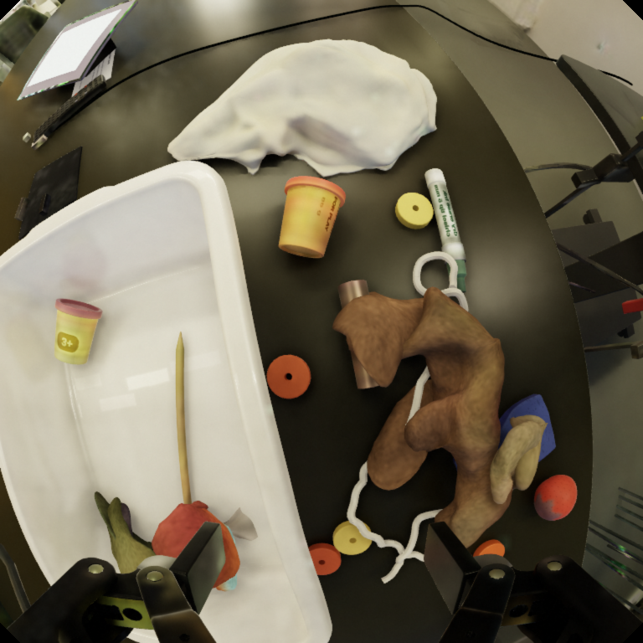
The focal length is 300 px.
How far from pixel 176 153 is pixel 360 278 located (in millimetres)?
233

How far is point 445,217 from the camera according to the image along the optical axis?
0.249 m

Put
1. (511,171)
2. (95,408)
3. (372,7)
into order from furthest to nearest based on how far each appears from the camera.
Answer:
(372,7) > (511,171) > (95,408)

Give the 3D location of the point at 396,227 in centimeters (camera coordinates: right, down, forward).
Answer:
(7.0, -8.8, 26.7)

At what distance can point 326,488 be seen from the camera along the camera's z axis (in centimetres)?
23.8

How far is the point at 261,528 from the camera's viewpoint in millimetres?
230

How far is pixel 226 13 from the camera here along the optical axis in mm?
331

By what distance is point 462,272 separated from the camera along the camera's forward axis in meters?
0.241

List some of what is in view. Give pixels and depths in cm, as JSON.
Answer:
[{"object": "tablet", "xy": [86, 69], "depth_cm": 27.0}, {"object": "thin wooden stick", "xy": [181, 431], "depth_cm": 23.5}, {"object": "white cloth", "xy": [362, 121], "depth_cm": 24.2}]

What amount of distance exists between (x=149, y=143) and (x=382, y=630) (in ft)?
2.100

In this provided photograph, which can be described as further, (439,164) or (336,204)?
(439,164)

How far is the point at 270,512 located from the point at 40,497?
0.795ft

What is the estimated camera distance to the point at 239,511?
0.759 feet

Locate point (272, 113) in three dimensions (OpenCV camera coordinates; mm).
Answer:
(-47, -201, 243)

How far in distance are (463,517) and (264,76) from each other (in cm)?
41.8

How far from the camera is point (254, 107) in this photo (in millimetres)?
243

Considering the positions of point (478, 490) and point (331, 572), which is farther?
point (331, 572)

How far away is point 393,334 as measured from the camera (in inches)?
8.58
